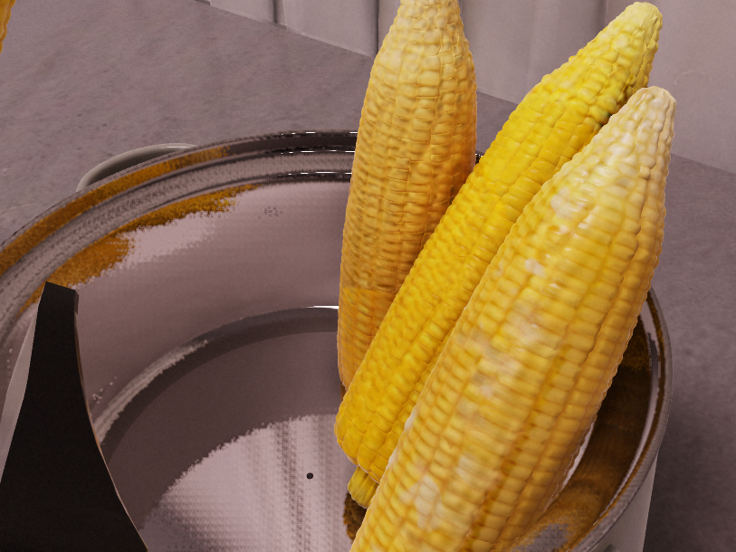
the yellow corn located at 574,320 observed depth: 0.226 m
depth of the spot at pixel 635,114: 0.231 m
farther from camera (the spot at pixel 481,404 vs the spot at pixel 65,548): the spot at pixel 481,404
